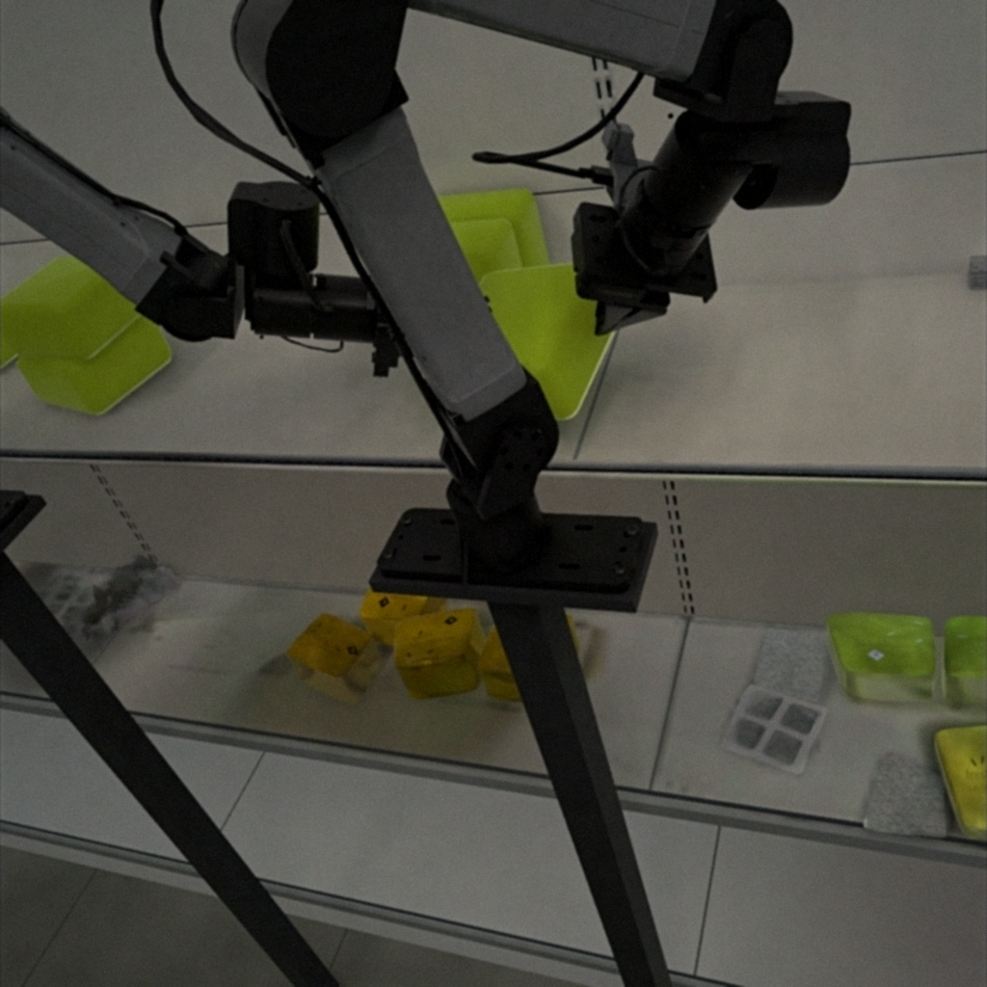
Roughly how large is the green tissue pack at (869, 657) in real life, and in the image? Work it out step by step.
Physical span ≈ 11.9 cm
Edges: (830, 657), (935, 657)
Span in the image = 935 - 830 = 105 px
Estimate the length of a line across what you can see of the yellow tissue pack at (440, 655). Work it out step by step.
Physical span ≈ 11.2 cm
Edges: (434, 613), (447, 695)
Span in the image = sqrt((447 - 434)^2 + (695 - 613)^2) = 83 px
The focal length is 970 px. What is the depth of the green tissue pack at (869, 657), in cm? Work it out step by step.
Distance = focal length * physical span / span in the image = 970 * 11.9 / 105 = 109.9 cm
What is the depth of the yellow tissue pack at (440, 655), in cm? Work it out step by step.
Distance = focal length * physical span / span in the image = 970 * 11.2 / 83 = 130.9 cm
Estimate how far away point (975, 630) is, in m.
1.115
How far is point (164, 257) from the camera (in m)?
0.778
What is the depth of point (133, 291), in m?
0.793
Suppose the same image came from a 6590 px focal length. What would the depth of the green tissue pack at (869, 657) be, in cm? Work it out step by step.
Distance = focal length * physical span / span in the image = 6590 * 11.9 / 105 = 746.9 cm
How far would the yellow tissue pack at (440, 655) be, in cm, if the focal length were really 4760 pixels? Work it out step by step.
Distance = focal length * physical span / span in the image = 4760 * 11.2 / 83 = 642.3 cm
